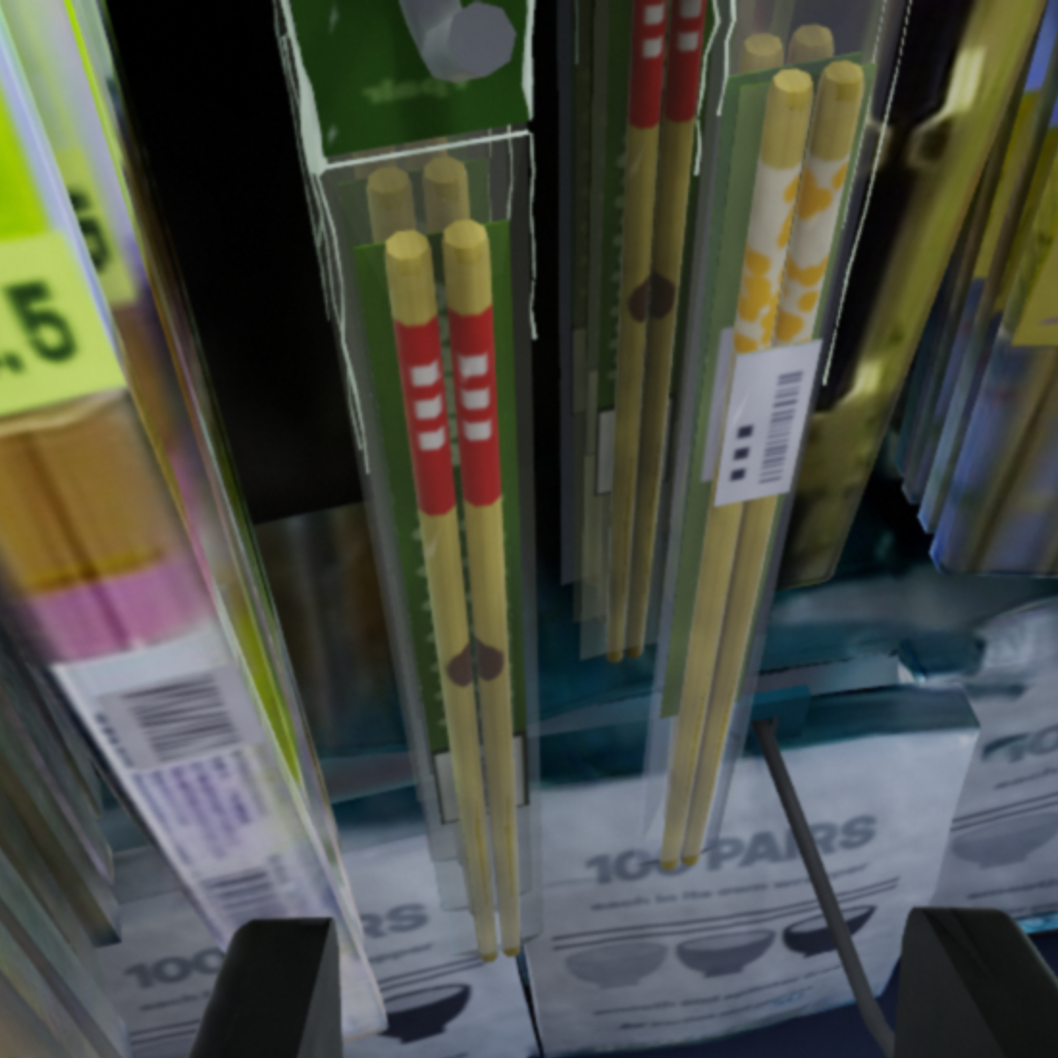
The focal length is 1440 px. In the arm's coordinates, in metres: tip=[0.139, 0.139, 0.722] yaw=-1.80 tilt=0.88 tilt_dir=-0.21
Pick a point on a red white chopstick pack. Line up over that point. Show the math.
Red white chopstick pack: pixel (378, 105)
Spot straight below the gripper: below the image
Offset right in the image: about -0.021 m
Offset up in the image: about 0.098 m
Image right, in the arm's axes = (cos(yaw), sin(yaw)) = (cos(-1.80), sin(-1.80)) = (-0.227, -0.974)
Image up, in the arm's axes = (-sin(yaw), cos(yaw)) = (0.974, -0.227)
Move = offset right * image right + offset up * image up = -0.021 * (-0.227, -0.974) + 0.098 * (0.974, -0.227) = (0.100, -0.002) m
Goal = tip + move = (0.139, 0.139) + (0.100, -0.002) = (0.239, 0.137) m
Length of the move = sqrt(0.100^2 + (-0.002)^2) = 0.100 m
Lined up before moving (within 0.02 m)? 0.100 >= 0.02, so no
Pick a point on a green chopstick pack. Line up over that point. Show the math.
Green chopstick pack: pixel (789, 68)
Spot straight below the gripper: below the image
Offset right in the image: about 0.029 m
Offset up in the image: about 0.127 m
Image right, in the arm's axes = (cos(yaw), sin(yaw)) = (cos(-1.80), sin(-1.80)) = (-0.227, -0.974)
Image up, in the arm's axes = (-sin(yaw), cos(yaw)) = (0.974, -0.227)
Move = offset right * image right + offset up * image up = 0.029 * (-0.227, -0.974) + 0.127 * (0.974, -0.227) = (0.117, -0.057) m
Goal = tip + move = (0.139, 0.139) + (0.117, -0.057) = (0.256, 0.082) m
Length of the move = sqrt(0.117^2 + (-0.057)^2) = 0.130 m
Lined up before moving (within 0.02 m)? 0.130 >= 0.02, so no
